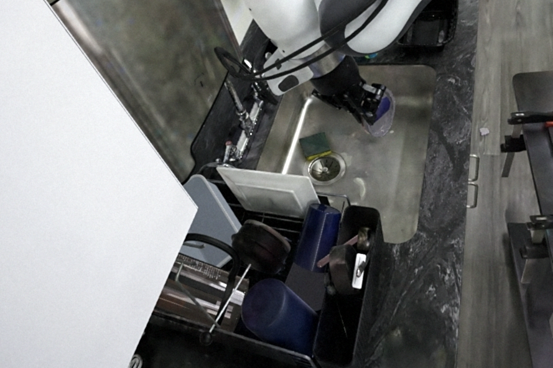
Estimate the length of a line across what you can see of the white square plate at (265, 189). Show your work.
Actual span ≈ 17.6 cm
Edges: (230, 189), (318, 199)
Span in pixels = sqrt((318 - 230)^2 + (199 - 189)^2) = 89 px
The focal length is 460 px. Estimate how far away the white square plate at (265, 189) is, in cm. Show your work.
Depth = focal length * actual span / span in pixels = 460 * 17.6 / 89 = 91.0 cm
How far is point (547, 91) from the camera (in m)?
1.069
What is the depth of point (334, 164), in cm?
128.5
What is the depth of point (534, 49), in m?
2.207
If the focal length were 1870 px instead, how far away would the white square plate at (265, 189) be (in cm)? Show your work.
Depth = focal length * actual span / span in pixels = 1870 * 17.6 / 89 = 369.8 cm
